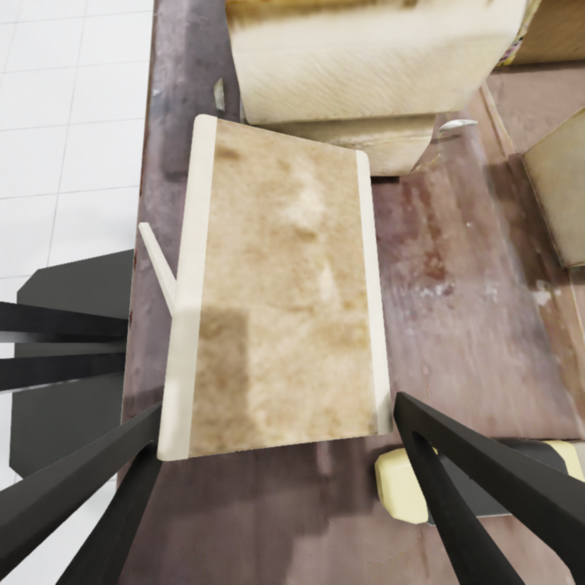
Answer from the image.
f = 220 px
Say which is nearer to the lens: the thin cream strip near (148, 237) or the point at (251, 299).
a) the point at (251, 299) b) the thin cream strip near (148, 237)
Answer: a) the point at (251, 299)
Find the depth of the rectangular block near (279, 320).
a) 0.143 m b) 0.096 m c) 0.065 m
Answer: b) 0.096 m
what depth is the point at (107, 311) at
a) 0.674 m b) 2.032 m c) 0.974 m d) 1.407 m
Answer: a) 0.674 m
